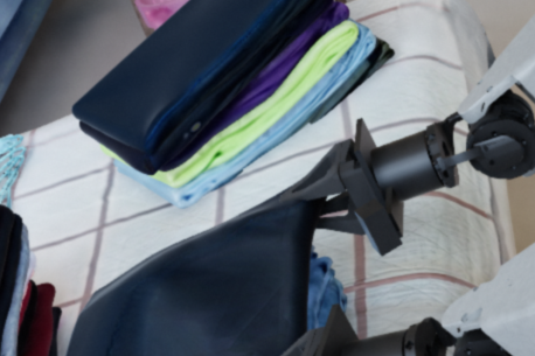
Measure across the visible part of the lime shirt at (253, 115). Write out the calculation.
Real span ≈ 31.7 cm
Opposite edges: (168, 184), (358, 32)
Apparent span = √((358 - 168)² + (184 - 32)²) = 243 px
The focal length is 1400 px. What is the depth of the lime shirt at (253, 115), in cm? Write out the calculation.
Depth = focal length · real span / apparent span = 1400 · 31.7 / 243 = 182.6 cm
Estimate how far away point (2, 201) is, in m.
2.022
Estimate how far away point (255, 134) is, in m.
1.764
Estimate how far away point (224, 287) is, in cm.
128.1
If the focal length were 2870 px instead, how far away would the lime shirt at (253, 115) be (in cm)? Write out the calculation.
Depth = focal length · real span / apparent span = 2870 · 31.7 / 243 = 374.4 cm
